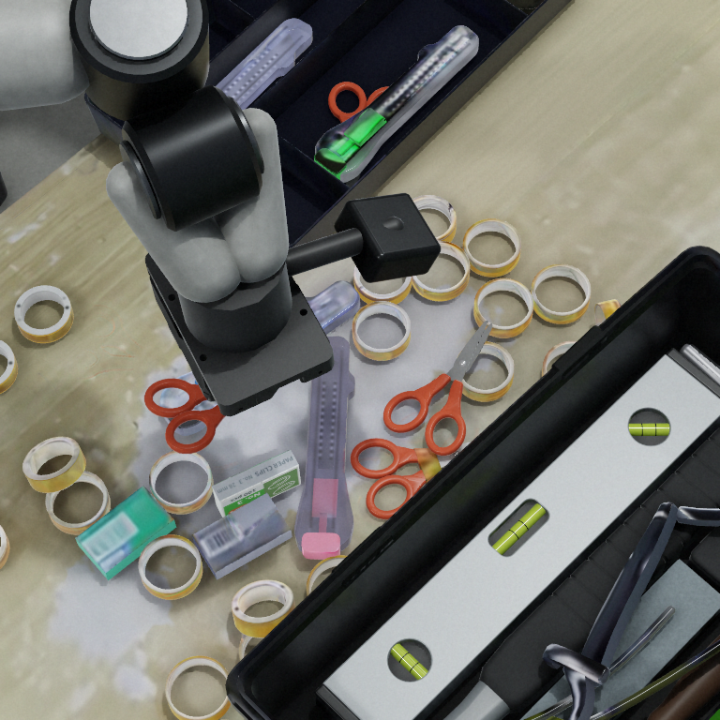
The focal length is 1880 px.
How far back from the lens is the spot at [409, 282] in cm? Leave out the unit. 116.6
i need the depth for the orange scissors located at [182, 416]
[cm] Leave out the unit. 104.1
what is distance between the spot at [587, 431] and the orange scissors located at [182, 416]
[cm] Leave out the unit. 23.9
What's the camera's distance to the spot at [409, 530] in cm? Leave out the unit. 102.1
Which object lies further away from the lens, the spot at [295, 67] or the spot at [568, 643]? spot at [295, 67]
